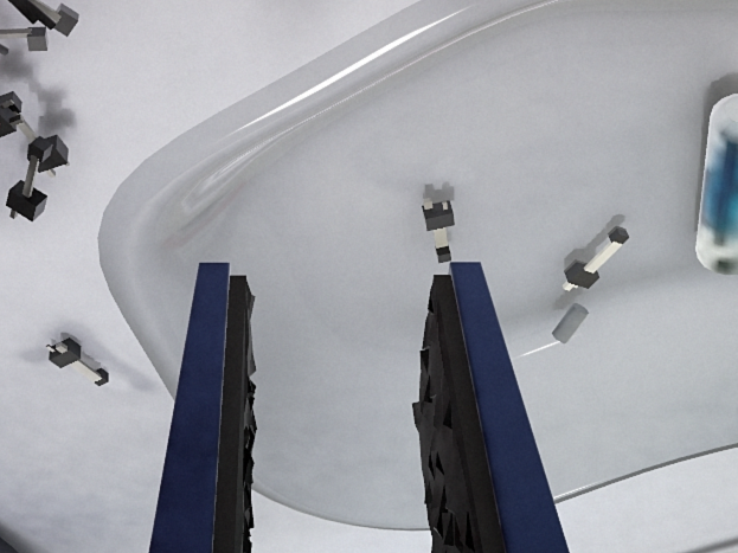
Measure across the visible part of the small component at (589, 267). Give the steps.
Real size ≈ 1.9 cm
Edge pixels: (567, 290), (626, 231)
Size in the image = √((626 - 567)² + (290 - 231)²) = 83 px
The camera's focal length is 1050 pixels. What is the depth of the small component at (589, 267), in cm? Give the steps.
Depth = focal length × real size / size in the image = 1050 × 1.9 / 83 = 24.0 cm
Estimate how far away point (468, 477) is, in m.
0.10
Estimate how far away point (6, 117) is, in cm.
17.5
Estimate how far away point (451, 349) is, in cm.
11.5
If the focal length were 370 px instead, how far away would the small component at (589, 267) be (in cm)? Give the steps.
Depth = focal length × real size / size in the image = 370 × 1.9 / 83 = 8.5 cm
